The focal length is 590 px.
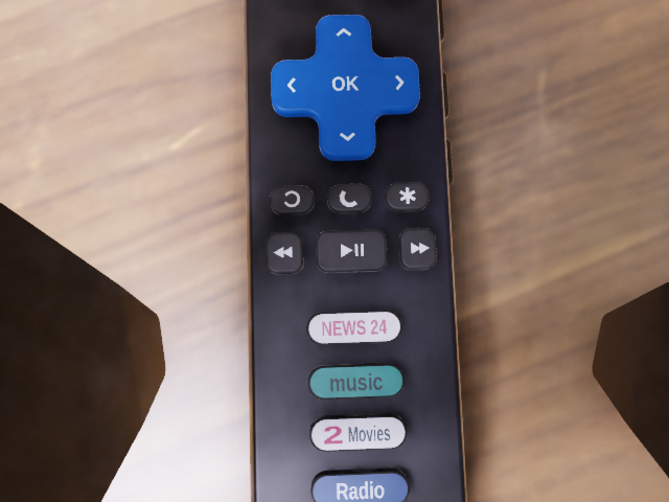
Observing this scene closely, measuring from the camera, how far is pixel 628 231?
135 mm

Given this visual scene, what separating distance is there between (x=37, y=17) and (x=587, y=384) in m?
0.153

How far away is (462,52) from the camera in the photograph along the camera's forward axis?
0.140 meters

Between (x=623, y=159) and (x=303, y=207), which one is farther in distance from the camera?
(x=623, y=159)

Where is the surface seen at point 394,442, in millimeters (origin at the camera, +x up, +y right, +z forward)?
(-35, 11, 107)

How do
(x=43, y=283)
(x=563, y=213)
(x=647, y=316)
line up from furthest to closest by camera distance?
(x=563, y=213), (x=647, y=316), (x=43, y=283)

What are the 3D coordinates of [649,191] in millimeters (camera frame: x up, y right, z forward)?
(14, 73, 136)

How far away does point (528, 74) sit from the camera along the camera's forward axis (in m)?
0.139

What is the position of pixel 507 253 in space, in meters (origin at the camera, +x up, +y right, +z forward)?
(-0.001, 0.039, 0.134)

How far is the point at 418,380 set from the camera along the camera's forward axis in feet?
0.364

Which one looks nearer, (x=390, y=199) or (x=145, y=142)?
(x=390, y=199)

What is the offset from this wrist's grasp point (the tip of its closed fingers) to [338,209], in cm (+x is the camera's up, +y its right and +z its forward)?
(2.3, -0.7, 1.2)

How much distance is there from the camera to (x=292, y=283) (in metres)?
0.113

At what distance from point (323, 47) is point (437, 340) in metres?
0.061

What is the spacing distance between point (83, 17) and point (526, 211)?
0.114 meters

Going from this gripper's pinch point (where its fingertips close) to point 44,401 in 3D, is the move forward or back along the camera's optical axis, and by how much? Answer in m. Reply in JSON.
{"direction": "back", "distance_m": 0.038}

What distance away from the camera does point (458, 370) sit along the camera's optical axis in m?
0.112

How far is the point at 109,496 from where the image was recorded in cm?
12.6

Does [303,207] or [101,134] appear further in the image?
[101,134]

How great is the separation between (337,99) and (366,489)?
0.240 ft

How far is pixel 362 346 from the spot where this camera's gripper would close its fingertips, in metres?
0.012

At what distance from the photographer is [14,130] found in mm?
136

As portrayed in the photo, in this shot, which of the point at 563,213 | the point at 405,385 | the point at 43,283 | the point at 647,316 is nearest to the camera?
the point at 43,283

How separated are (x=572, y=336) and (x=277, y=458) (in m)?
0.071

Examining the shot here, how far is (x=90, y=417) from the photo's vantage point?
0.238 ft

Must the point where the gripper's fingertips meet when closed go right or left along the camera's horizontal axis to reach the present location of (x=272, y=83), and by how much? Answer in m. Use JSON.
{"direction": "left", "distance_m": 0.020}

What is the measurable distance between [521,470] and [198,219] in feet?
0.298
